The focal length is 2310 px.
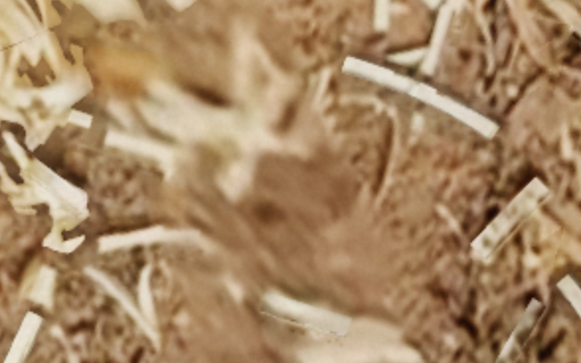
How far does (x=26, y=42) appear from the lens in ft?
2.538

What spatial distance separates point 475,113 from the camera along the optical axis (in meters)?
0.754

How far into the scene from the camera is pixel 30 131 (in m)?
0.774

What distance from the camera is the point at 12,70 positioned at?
774mm

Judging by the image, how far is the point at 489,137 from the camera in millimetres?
752

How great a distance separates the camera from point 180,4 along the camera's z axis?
77.2cm

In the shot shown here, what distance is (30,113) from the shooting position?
77.4 cm

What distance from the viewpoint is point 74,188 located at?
30.47 inches

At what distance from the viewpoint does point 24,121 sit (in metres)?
0.774
